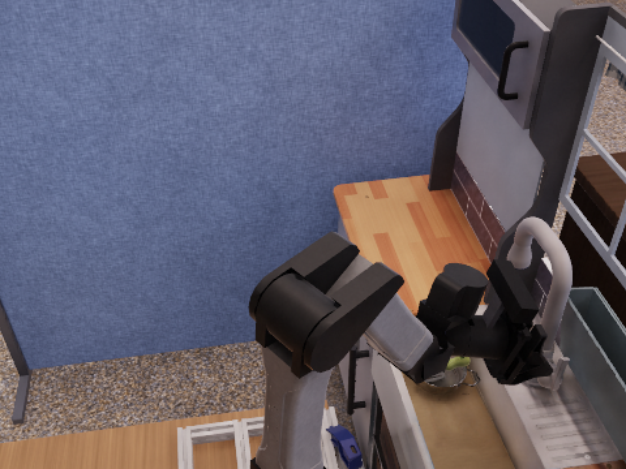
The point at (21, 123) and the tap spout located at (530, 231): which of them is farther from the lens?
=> the point at (21, 123)
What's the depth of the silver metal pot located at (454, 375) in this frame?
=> 4.1 feet
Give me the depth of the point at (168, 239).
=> 5.2 feet
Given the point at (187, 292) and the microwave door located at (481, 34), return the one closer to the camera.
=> the microwave door located at (481, 34)
